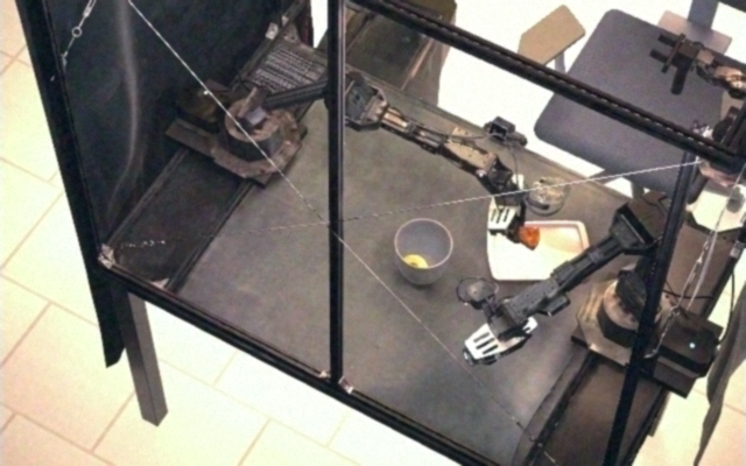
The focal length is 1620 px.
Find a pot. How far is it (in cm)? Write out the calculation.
Pixel: (433, 246)
Edge pixels: (423, 219), (423, 283)
Span in the image = 283 - 219 = 64 px
True span: about 14.0 cm
Depth = focal length * true span / span in the image = 1620 * 14.0 / 64 = 354.4 cm
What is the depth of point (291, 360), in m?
3.402
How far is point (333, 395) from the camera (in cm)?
338.5
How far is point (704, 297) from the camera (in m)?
3.443
